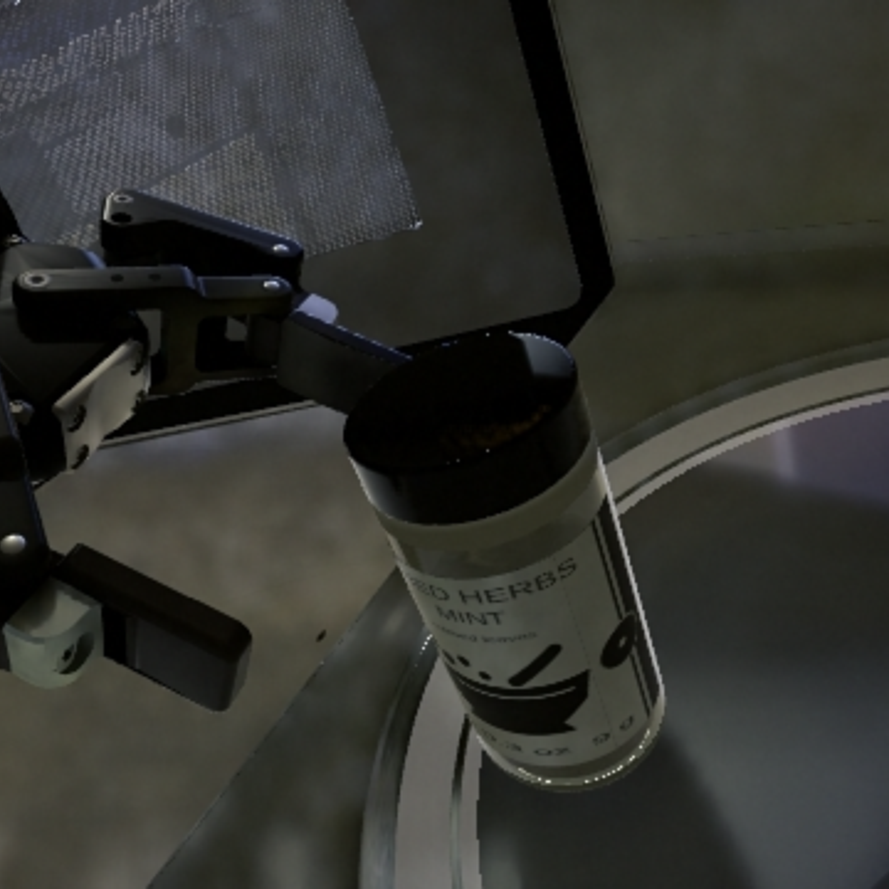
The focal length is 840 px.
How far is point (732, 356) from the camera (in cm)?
28.2
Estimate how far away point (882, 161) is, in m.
0.269
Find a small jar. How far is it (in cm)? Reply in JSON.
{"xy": [596, 702], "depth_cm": 16.3}
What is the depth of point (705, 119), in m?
0.293
